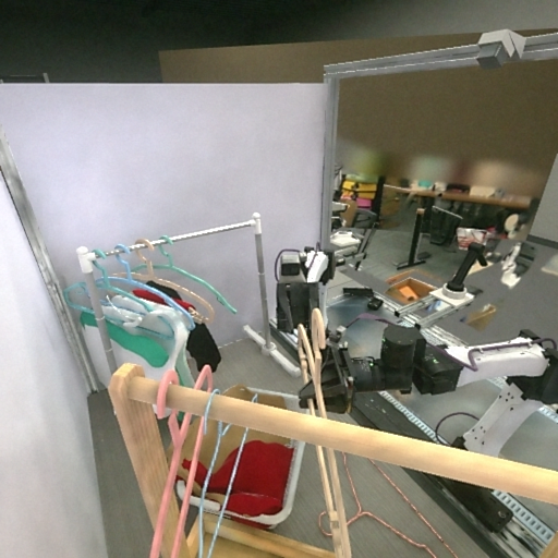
- Distance of the wooden clothes rack located at (331, 432) from camera < 30 centimetres?
- No.
- I'd like the distance from the camera to the beige hanger located at (343, 538). No need to be exact. Don't use digits.
- Thirty-five centimetres.
- Does the green garment located at (152, 350) appear deeper in the image than the thick pink hanger located at (169, 485)?
- Yes.
